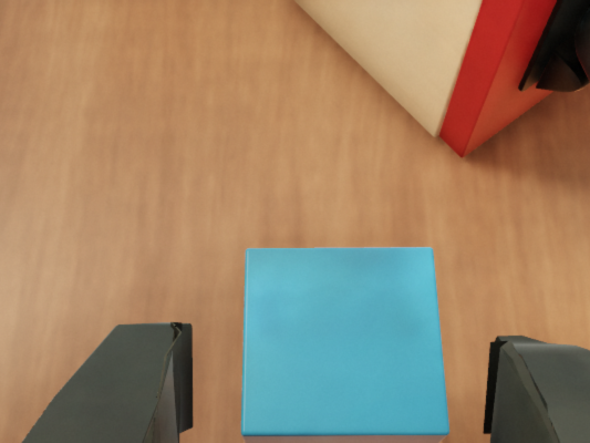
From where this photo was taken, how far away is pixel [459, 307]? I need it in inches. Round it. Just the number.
7
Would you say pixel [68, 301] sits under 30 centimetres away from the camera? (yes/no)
yes
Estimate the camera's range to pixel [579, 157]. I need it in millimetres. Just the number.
191
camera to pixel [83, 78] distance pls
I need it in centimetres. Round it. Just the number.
20
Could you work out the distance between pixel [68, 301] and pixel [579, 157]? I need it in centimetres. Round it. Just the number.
13
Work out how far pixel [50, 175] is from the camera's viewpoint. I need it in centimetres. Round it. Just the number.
19
